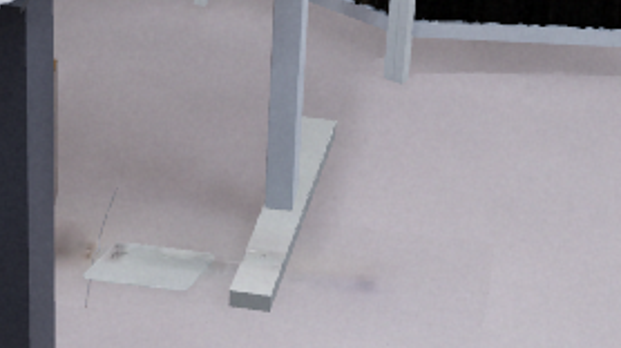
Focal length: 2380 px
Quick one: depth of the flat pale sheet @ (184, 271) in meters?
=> 4.06 metres
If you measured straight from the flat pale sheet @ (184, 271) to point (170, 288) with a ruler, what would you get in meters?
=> 0.06 metres
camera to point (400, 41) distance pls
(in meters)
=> 4.67 metres
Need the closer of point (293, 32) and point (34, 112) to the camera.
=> Point (34, 112)
